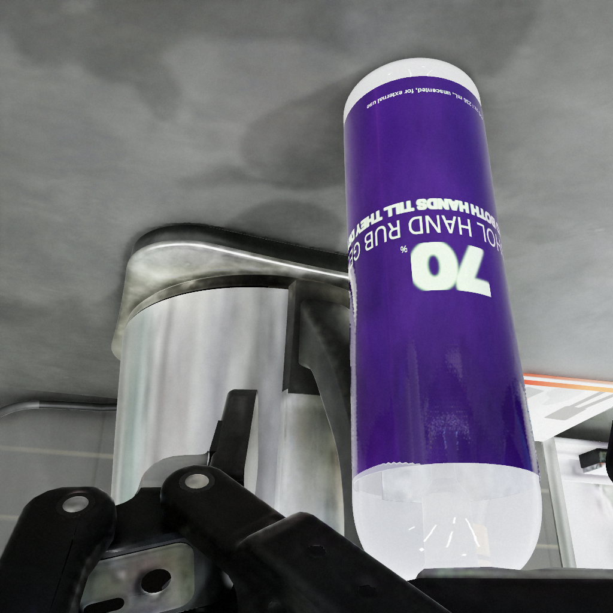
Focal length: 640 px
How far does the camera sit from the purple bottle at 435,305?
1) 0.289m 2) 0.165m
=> 2
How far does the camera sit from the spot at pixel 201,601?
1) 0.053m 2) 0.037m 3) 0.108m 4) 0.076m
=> 3
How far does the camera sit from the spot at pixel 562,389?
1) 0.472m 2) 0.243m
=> 1
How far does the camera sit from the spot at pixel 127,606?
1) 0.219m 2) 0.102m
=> 2
